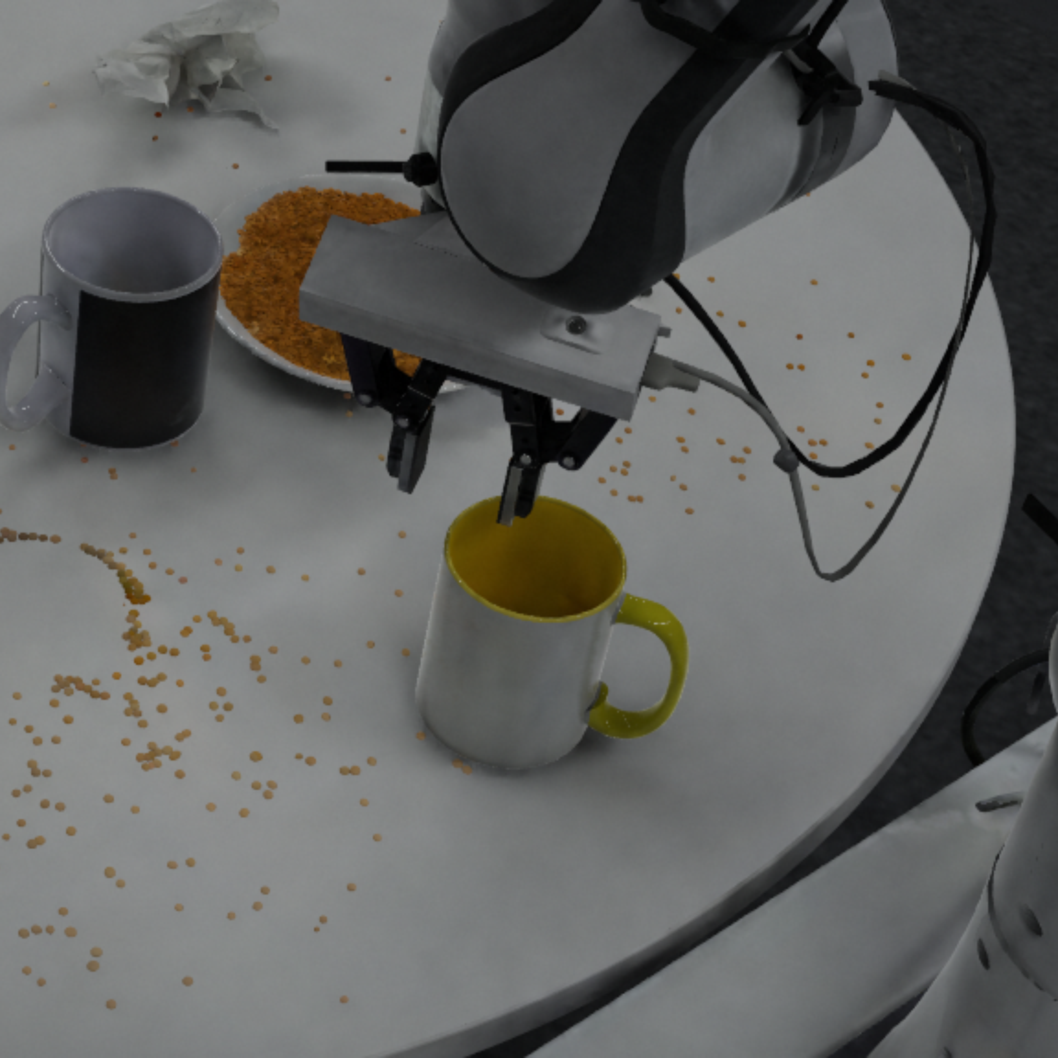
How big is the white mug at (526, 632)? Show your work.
Actual span ≈ 11.7 cm
Endpoints: (430, 614), (688, 664)
Apparent span = √((688 − 430)² + (664 − 614)²) = 263 px
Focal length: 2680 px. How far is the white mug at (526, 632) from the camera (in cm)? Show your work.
Depth = focal length × actual span ÷ apparent span = 2680 × 11.7 ÷ 263 = 119.2 cm
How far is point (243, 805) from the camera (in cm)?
118.6
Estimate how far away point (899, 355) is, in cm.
149.6
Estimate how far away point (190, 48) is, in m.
1.564
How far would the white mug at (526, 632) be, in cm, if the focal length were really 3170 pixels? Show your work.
Depth = focal length × actual span ÷ apparent span = 3170 × 11.7 ÷ 263 = 141.0 cm
